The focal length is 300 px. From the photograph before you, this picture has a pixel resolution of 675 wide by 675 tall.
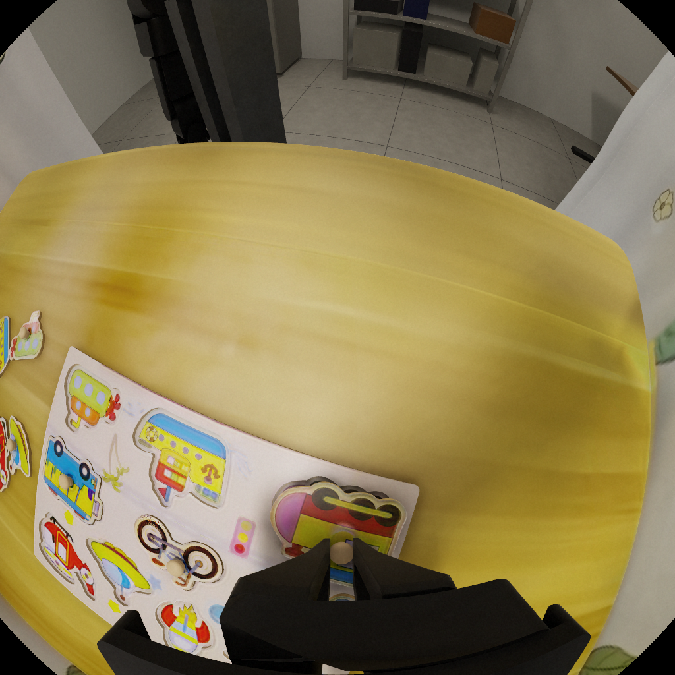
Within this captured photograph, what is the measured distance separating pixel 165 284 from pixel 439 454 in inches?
8.91

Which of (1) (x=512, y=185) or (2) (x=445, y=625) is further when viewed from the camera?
(1) (x=512, y=185)

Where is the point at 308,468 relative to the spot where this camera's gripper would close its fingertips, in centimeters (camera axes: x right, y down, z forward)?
(-1.8, -2.7, 4.0)

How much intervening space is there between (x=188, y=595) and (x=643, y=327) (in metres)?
0.45

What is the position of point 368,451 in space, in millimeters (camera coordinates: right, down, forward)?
(18, 67, 169)

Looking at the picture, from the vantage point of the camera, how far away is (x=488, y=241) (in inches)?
8.48

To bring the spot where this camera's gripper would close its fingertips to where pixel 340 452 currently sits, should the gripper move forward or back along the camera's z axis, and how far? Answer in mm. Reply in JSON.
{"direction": "forward", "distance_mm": 48}

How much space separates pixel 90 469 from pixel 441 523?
243 mm

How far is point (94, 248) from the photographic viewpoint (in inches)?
8.57

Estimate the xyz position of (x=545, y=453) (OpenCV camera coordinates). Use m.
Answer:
(0.144, 0.081, 0.164)

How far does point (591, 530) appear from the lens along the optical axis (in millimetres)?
142

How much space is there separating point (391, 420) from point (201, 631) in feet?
0.67

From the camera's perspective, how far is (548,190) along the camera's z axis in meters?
1.23

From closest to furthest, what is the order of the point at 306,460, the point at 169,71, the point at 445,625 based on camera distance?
the point at 445,625 < the point at 306,460 < the point at 169,71

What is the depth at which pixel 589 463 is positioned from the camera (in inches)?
6.29

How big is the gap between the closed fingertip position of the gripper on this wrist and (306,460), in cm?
5.6

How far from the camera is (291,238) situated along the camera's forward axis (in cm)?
21.4

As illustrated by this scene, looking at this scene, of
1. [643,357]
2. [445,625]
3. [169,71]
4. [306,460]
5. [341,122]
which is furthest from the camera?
[341,122]

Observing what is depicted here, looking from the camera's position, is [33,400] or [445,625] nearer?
[445,625]

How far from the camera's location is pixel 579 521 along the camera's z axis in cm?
14.6

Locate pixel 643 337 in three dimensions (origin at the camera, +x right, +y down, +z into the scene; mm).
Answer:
(303, 0, 190)

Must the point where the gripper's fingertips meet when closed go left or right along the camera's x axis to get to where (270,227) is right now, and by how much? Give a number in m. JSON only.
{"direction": "left", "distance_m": 0.053}

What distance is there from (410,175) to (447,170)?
127.1 cm

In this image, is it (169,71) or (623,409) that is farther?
(169,71)

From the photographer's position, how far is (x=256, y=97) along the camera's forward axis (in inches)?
12.58

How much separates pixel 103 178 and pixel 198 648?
1.552ft

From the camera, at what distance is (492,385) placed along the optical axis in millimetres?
180
